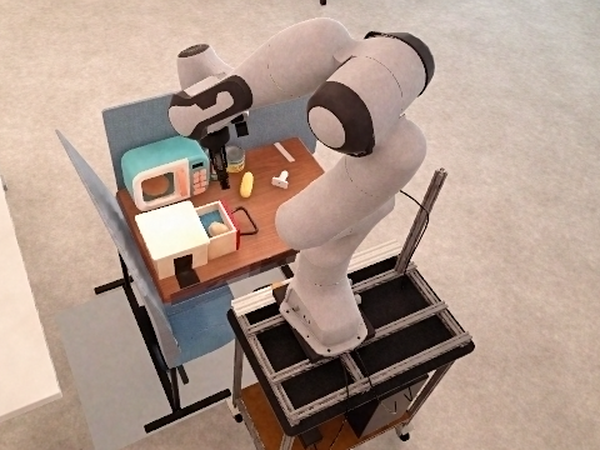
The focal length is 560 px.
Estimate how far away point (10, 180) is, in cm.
249.2
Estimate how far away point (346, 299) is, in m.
1.252
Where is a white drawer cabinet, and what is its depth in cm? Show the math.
Position in the image: (176, 235)
Opposite edges: (163, 207), (193, 283)
Size in pixels = sqrt((193 - 163)^2 + (283 - 207)^2) = 82 px
Physical size ≈ 20.9 cm
Distance = focal length * physical size / size in pixels = 560 * 20.9 / 82 = 142.7 cm
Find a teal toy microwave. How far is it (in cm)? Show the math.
Position in the image: (170, 169)
Opposite edges: (125, 184), (208, 159)
Size in pixels = sqrt((208 - 125)^2 + (184 - 159)^2) = 87 px
Physical size ≈ 23.7 cm
Distance = focal length * physical size / size in pixels = 560 * 23.7 / 87 = 152.6 cm
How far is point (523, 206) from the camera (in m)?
2.526
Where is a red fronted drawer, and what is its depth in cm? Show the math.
Position in the image: (231, 239)
Opposite edges: (219, 201), (235, 251)
Size in pixels = sqrt((235 - 219)^2 + (251 - 201)^2) = 52 px
Physical size ≈ 13.8 cm
Distance = focal length * physical size / size in pixels = 560 * 13.8 / 52 = 148.6 cm
